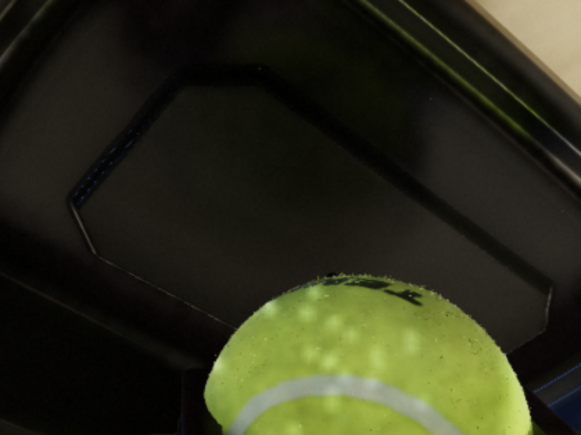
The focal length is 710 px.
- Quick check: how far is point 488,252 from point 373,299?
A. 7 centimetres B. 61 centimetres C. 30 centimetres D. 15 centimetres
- A.
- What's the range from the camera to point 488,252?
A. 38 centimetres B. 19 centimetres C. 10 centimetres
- B.
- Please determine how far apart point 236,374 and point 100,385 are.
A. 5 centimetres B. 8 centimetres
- B.
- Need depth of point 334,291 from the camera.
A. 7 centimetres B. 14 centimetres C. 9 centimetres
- B.
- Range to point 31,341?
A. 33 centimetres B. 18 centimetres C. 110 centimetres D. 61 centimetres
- B.
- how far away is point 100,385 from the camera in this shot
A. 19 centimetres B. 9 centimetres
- A.
